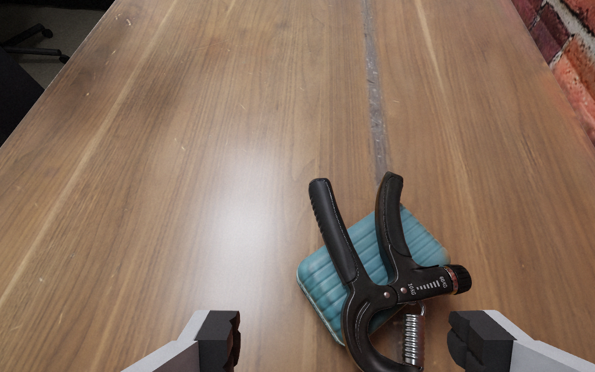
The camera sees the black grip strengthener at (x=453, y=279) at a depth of 192 millimetres.
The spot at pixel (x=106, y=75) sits 395 millimetres from the camera.
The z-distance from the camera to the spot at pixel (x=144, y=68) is 403 millimetres.
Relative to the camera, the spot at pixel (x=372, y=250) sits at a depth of 222 millimetres.
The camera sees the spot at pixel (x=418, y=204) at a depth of 297 millimetres.
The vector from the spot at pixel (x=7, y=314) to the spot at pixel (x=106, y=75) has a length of 319 millimetres.
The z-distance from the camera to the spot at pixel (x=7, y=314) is 240 millimetres.
